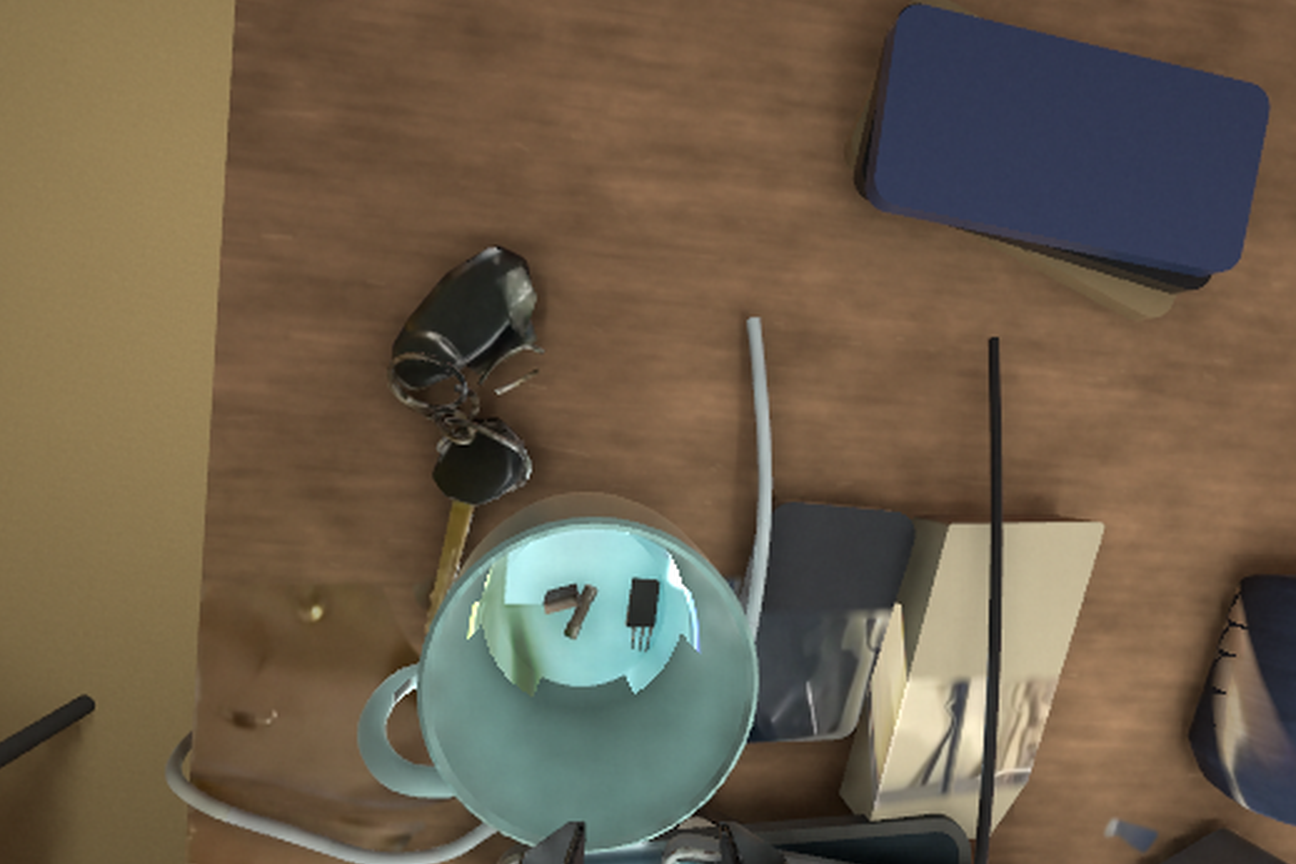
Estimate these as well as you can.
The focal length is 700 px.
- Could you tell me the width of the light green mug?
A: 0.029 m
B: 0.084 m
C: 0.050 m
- B
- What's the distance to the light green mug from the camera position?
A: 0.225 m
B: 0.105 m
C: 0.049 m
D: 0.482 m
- A
